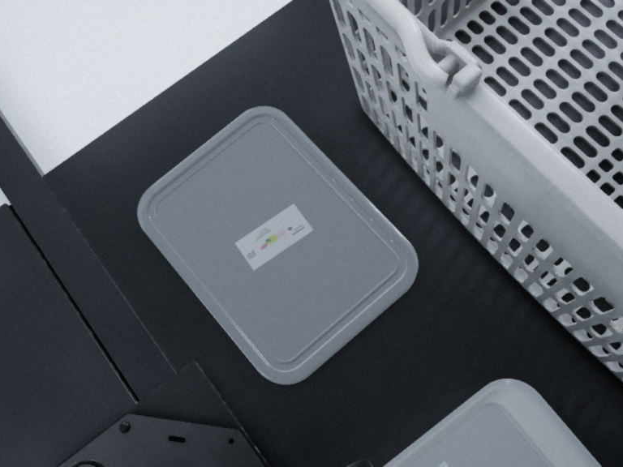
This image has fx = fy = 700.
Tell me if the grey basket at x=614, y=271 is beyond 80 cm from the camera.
no
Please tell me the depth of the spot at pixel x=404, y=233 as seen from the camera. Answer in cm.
55.5 cm
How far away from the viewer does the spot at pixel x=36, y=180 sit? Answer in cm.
58.9 cm
